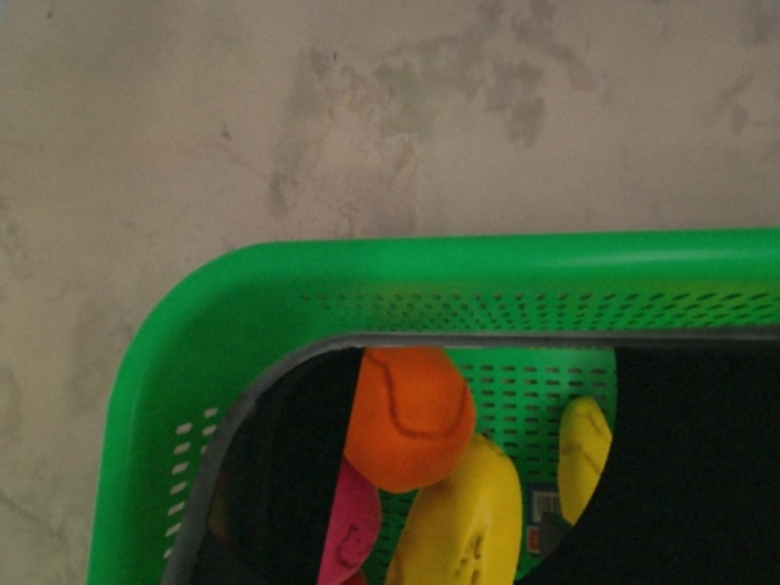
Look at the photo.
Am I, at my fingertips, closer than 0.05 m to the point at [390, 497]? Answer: no
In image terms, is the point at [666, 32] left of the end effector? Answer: no
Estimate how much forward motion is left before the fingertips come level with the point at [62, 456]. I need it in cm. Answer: Roughly 11.6 cm ahead of the tips.
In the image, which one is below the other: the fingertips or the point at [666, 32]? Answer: In the image, the fingertips are below the point at [666, 32].
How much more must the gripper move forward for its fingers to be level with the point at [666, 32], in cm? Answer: The point at [666, 32]: 16.0 cm.
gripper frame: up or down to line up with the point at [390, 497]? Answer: It's down.
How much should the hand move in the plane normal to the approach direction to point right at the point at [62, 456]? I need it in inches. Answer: Move the gripper 9.3 in left and 3.0 in down.
